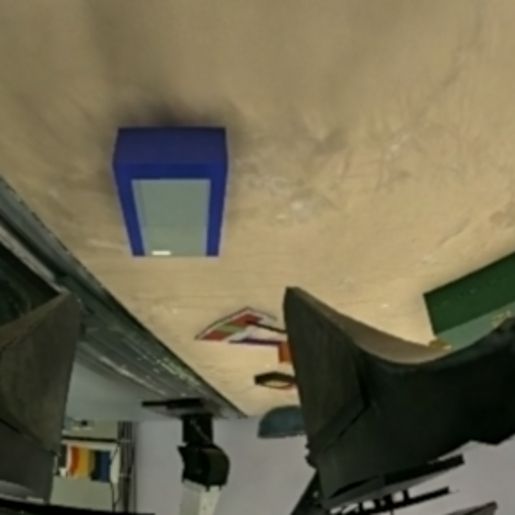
Would the blue rectangular container at (152, 202) make it through a 7 centimeters-wide passage? (yes/no)
Answer:
yes
